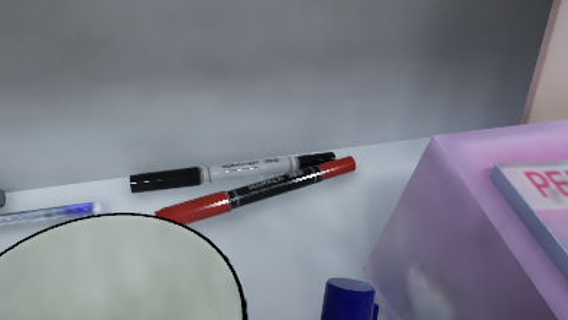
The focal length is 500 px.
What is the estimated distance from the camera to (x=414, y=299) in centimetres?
23.4

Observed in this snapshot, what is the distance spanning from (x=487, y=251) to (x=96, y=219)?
149 millimetres

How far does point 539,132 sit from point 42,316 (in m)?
0.230

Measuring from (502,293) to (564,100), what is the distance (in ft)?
0.436

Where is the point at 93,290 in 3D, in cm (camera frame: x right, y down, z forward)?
(-7.8, 5.3, 20.1)

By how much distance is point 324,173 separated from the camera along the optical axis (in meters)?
0.332

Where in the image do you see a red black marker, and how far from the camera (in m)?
(291, 183), 0.322 m

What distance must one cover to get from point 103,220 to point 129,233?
1.1 centimetres

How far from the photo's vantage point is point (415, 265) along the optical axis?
0.235 meters

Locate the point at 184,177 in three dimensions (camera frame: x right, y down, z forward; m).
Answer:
(-0.064, 0.011, 0.320)

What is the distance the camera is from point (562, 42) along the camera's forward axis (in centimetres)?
24.3

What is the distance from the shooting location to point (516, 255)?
178 millimetres

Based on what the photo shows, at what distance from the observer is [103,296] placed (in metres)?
0.205

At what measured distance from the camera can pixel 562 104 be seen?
0.871 ft

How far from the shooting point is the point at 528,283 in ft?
0.563
